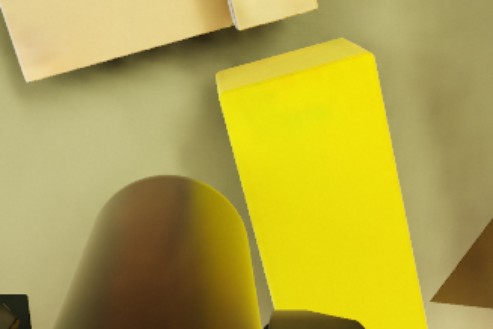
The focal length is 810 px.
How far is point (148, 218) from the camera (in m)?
0.111
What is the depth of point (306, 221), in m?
0.154
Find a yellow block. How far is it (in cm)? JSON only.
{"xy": [282, 139], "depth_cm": 14.8}
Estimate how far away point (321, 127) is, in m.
0.148
